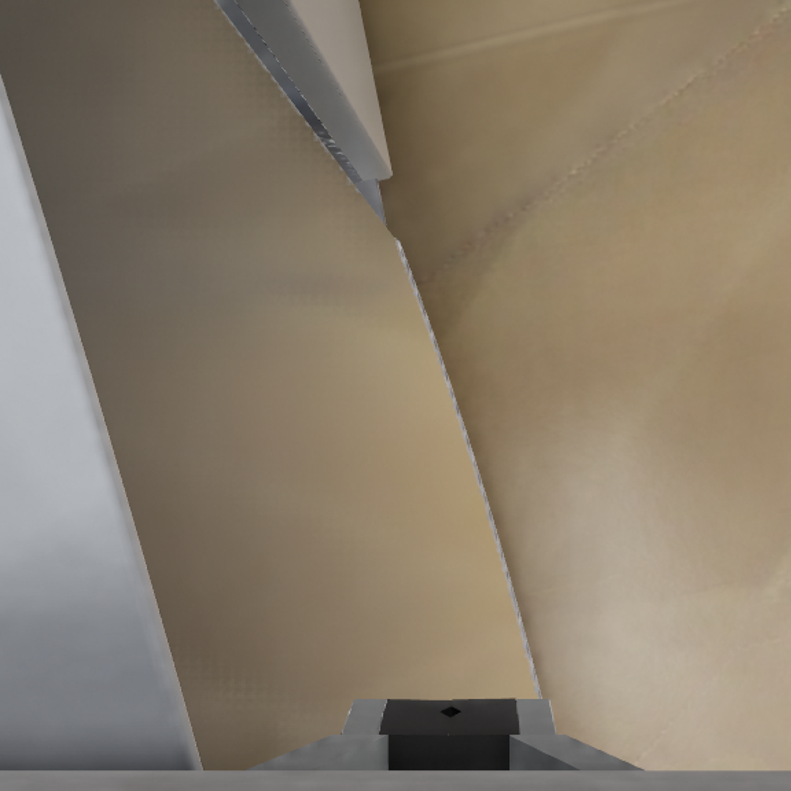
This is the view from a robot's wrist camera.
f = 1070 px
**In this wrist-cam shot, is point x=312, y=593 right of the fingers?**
No

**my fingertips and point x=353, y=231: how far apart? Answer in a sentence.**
Measured at the fingertips, my distance to point x=353, y=231 is 34.4 centimetres.

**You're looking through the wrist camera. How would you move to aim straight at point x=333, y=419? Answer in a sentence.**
Centering the claw on point x=333, y=419 means moving it 3.5 centimetres left and 3.9 centimetres up.

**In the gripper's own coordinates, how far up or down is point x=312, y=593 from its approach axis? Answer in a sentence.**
The vertical component of point x=312, y=593's offset from the gripper axis, in the wrist image, is 1.1 centimetres up.

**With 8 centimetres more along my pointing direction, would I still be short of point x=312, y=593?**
No

